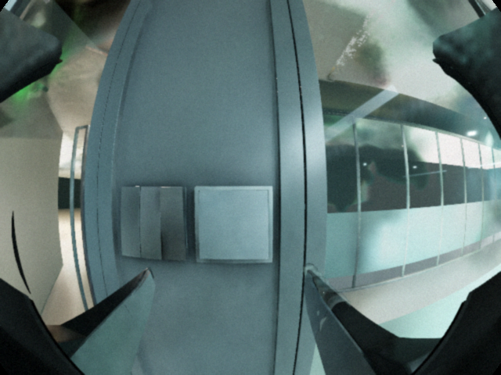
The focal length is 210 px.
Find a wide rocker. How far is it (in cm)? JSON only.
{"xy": [227, 219], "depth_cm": 22.3}
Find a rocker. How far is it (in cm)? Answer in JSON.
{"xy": [130, 193], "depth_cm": 22.7}
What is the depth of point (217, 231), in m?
0.221
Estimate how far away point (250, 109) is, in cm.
24.3
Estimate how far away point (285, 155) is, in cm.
23.0
